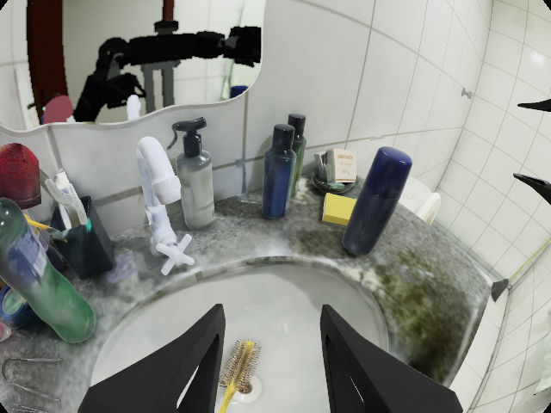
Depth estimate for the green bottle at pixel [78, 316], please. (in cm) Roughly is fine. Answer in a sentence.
Relative to the camera, the green bottle at pixel [78, 316] sits at a depth of 17 cm.
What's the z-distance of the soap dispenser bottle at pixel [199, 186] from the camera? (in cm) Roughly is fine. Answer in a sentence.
The range from the camera to the soap dispenser bottle at pixel [199, 186] is 30 cm.
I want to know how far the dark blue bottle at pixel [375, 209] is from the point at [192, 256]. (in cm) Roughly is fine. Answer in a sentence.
From the dark blue bottle at pixel [375, 209] to the point at [192, 256] it is 26 cm.
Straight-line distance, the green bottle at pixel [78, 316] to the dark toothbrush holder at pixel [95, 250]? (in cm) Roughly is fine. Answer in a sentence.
The actual distance between the green bottle at pixel [78, 316] and the dark toothbrush holder at pixel [95, 250] is close to 9 cm.
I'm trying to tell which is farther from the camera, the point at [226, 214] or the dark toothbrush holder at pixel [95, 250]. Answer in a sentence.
Of the point at [226, 214] and the dark toothbrush holder at pixel [95, 250], the one sitting further away is the point at [226, 214].
